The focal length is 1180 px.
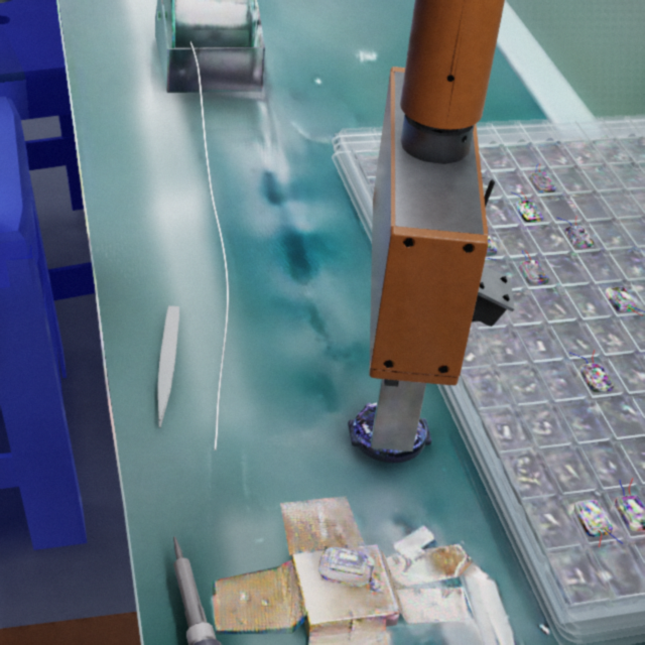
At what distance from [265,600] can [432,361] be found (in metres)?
0.158

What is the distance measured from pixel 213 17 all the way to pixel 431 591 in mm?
572

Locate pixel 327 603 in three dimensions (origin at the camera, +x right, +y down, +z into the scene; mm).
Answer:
(2, 143, 605)

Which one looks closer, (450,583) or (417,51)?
(417,51)

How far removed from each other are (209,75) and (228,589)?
52.3 cm

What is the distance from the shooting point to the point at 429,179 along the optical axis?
0.559 m

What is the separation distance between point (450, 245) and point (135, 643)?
77.0 cm

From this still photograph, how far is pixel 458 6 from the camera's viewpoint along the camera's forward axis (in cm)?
51.6

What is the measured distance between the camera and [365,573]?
618 millimetres

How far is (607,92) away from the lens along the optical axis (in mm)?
1122

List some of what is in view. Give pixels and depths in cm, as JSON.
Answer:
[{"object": "soldering iron", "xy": [201, 637], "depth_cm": 57.4}, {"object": "small electronic module", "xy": [336, 566], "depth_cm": 61.7}]

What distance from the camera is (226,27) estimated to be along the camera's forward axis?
1014 millimetres

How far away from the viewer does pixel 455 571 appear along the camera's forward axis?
2.107 feet

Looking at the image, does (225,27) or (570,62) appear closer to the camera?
(225,27)

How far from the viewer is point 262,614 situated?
61.0 cm

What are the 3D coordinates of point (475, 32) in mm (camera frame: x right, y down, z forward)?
(68, -128, 525)

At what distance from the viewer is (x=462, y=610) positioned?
2.045 feet

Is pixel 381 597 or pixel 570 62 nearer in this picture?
pixel 381 597
